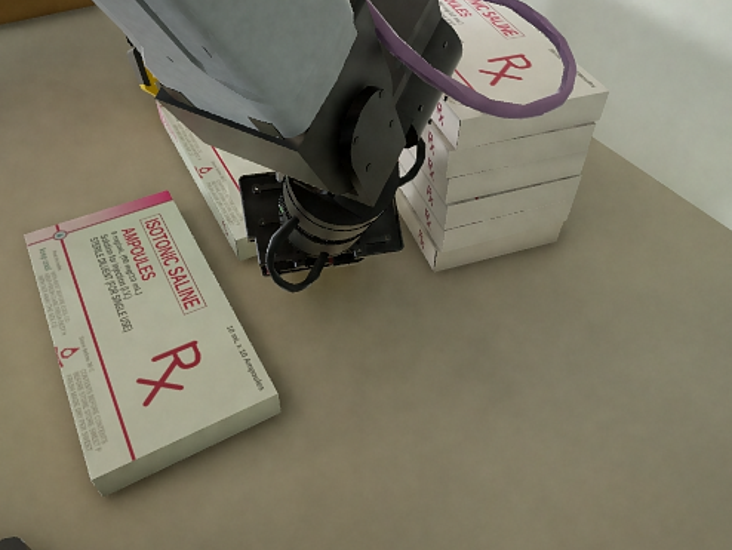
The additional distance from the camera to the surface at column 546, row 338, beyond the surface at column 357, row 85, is 8.2 inches.
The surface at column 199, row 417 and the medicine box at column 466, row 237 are 9.0 inches apart.
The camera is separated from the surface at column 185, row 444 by 14.2 inches.
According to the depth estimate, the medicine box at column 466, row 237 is 18.1 inches from the camera.
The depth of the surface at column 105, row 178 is 21.7 inches.
